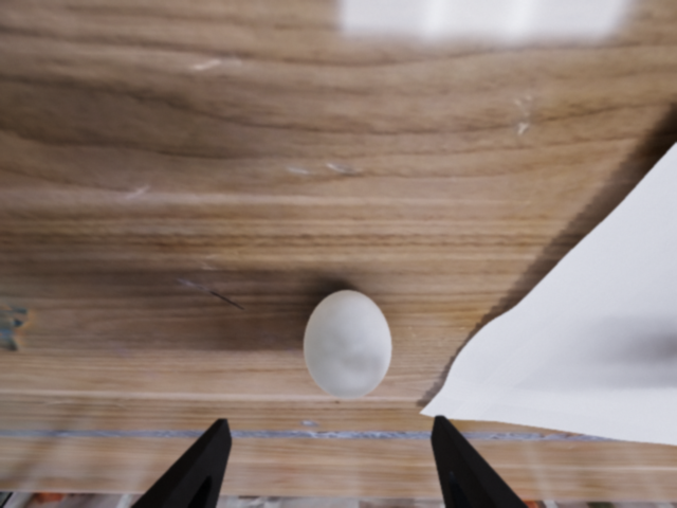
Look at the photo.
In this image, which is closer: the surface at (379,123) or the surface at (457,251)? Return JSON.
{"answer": "surface at (379,123)"}
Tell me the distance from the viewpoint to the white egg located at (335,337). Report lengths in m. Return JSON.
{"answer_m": 0.107}
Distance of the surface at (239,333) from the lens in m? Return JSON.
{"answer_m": 0.161}
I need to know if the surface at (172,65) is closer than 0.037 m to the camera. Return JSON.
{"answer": false}
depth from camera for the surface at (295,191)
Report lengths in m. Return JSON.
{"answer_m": 0.104}
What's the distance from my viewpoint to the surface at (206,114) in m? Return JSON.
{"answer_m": 0.088}
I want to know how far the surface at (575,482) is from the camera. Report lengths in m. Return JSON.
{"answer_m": 0.349}
